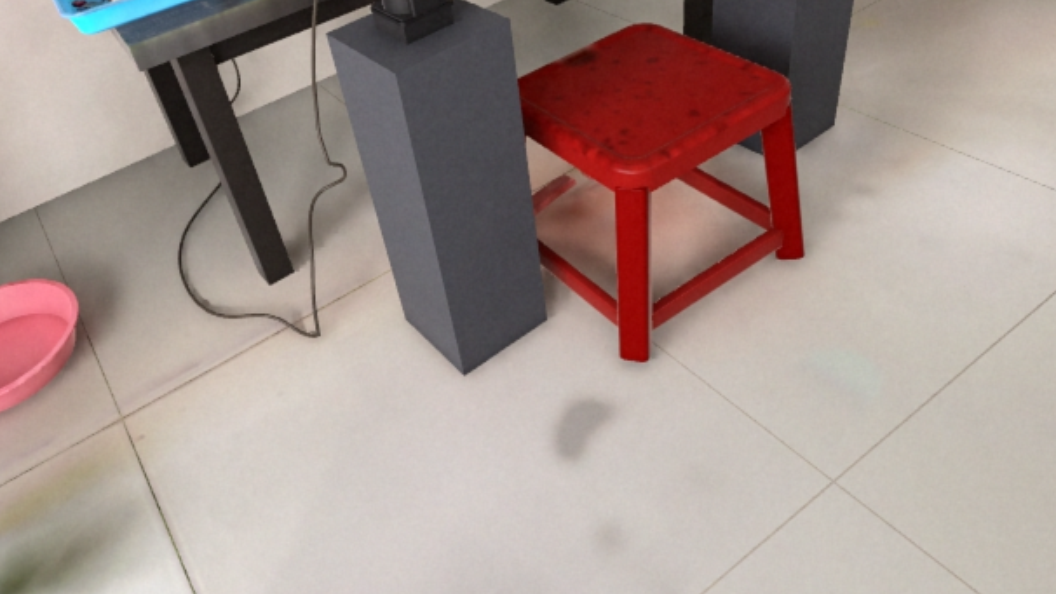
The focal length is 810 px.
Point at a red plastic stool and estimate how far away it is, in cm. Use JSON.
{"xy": [654, 98], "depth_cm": 97.5}
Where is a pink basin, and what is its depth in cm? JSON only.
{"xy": [21, 317], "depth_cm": 126.7}
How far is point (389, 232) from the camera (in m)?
1.006
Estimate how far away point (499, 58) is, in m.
0.833
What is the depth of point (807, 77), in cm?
120.7
